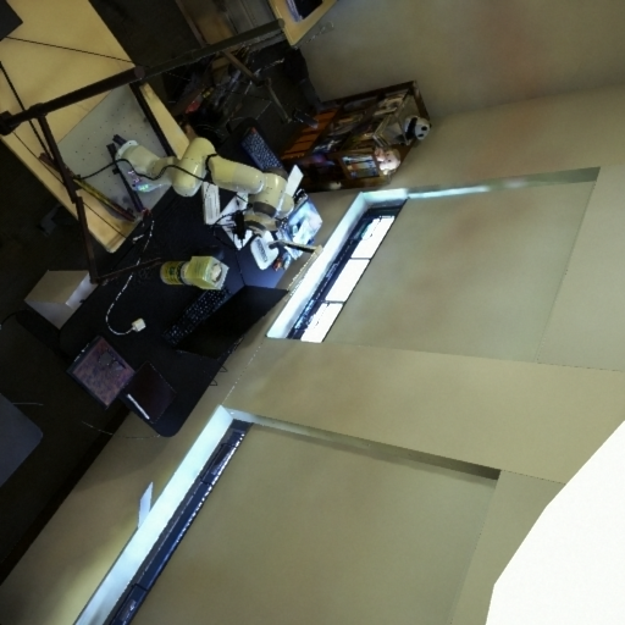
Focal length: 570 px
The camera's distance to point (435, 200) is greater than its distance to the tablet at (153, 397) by 0.82 metres.
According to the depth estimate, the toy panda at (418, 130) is 3.69 metres from the camera.
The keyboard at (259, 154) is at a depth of 3.06 metres.
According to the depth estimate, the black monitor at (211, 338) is 2.59 metres from the camera.
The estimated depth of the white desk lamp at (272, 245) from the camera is 3.16 metres.
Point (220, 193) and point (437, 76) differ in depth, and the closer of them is point (220, 193).
